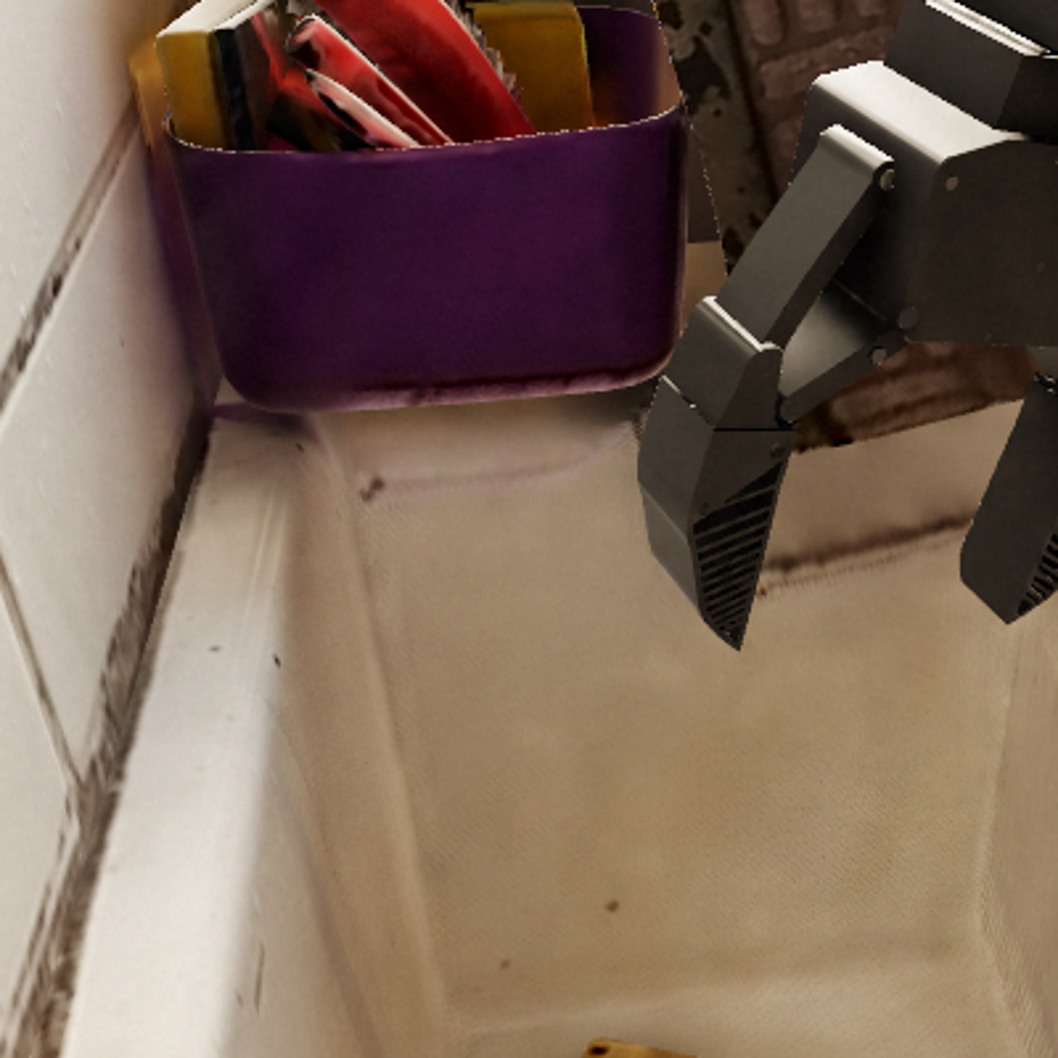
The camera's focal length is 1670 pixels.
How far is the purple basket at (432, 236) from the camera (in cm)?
52.7
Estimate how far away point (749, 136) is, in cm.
51.2
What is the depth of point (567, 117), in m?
0.60
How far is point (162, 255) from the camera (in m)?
0.53
